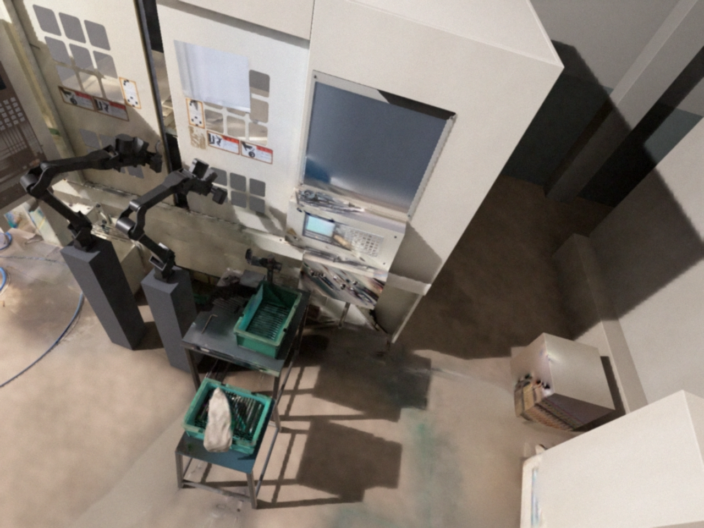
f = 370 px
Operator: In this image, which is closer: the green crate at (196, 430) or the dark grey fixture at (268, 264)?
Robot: the green crate
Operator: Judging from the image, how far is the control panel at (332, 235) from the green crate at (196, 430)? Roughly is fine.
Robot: 1.0 metres
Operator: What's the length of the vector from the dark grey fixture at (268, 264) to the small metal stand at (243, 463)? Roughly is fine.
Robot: 0.8 metres
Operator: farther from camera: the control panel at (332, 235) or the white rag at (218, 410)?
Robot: the control panel
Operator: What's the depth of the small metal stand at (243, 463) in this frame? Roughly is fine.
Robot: 1.5 metres
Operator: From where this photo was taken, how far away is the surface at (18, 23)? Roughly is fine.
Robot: 1.4 metres
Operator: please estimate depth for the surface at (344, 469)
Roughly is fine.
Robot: 2.1 metres
